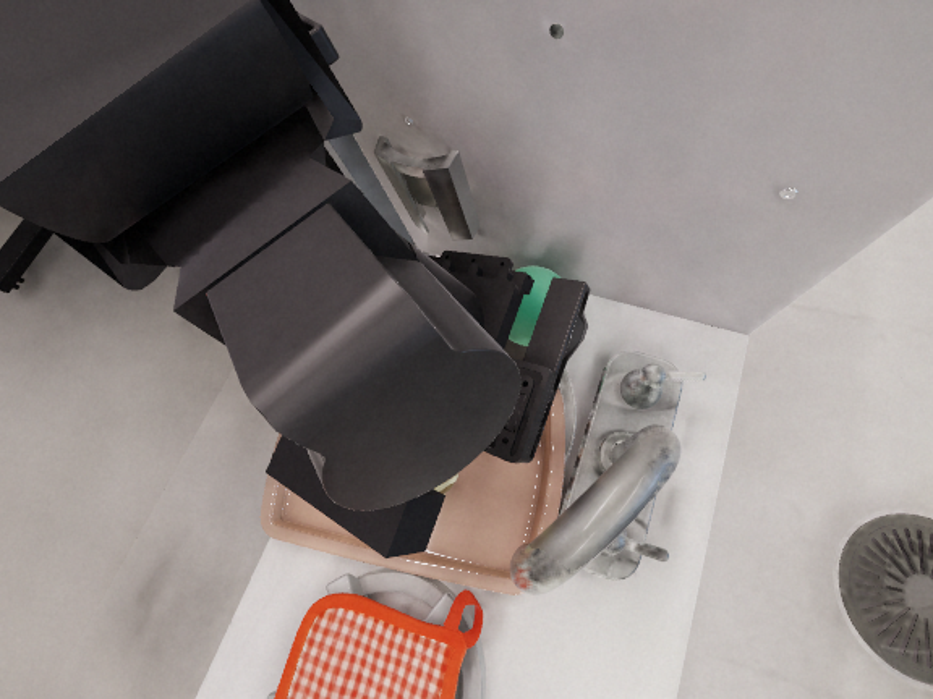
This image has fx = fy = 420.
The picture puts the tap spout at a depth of 0.154 m.
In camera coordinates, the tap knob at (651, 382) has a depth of 0.256 m.
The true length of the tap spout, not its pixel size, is 0.087 m.
